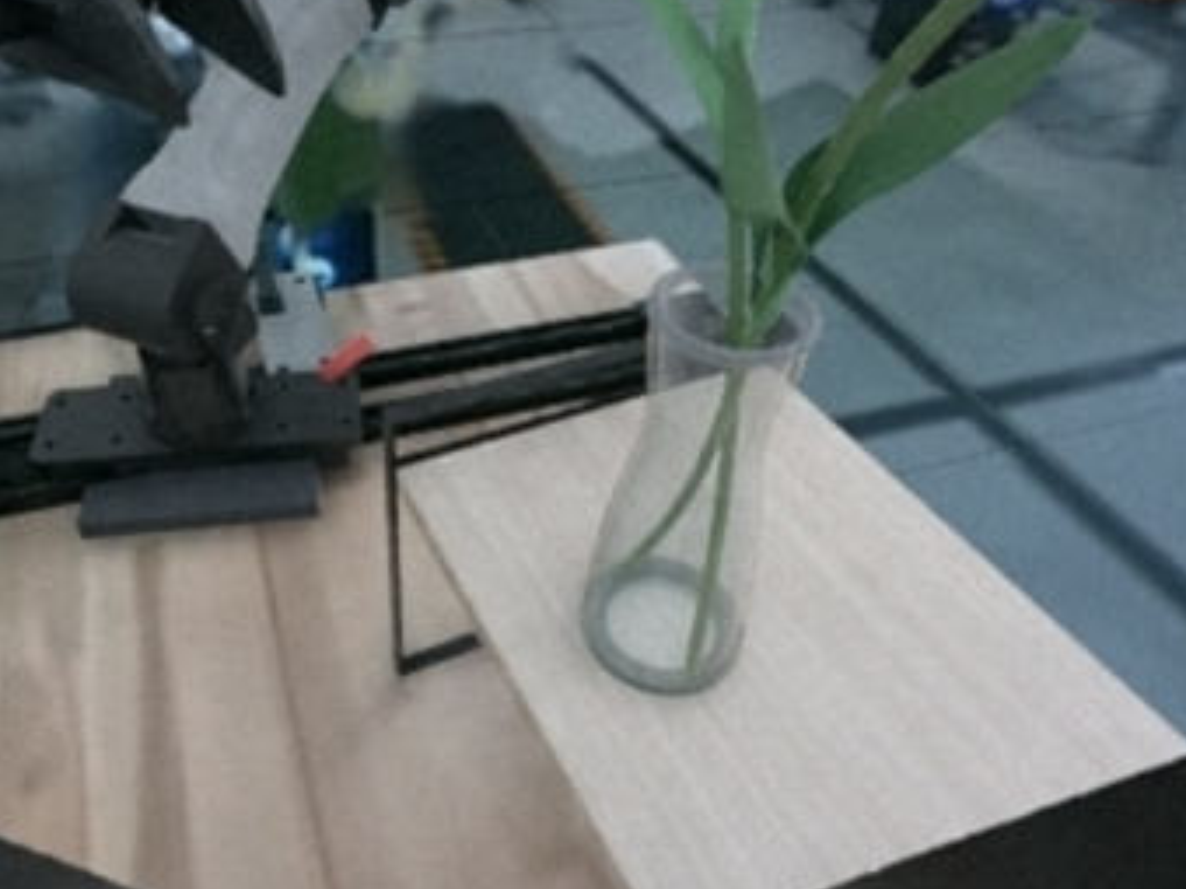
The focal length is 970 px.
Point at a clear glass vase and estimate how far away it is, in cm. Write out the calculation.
Location: (704, 470)
Endpoints: (626, 463), (762, 497)
Size in the image = sqrt((762 - 626)^2 + (497 - 463)^2) = 140 px
Physical size: about 4.2 cm
Distance from the camera = focal length * physical size / size in the image = 970 * 4.2 / 140 = 29.1 cm
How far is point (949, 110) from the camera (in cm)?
17.6
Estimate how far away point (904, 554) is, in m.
0.39
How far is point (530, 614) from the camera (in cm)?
36.0
